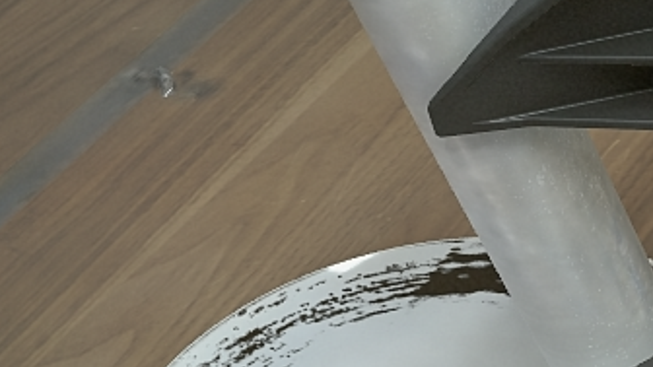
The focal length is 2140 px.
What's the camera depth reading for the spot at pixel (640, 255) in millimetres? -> roughly 683 mm
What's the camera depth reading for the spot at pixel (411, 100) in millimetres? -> roughly 624 mm
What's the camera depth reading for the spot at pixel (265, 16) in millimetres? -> roughly 998 mm
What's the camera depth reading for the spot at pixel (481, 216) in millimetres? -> roughly 653 mm
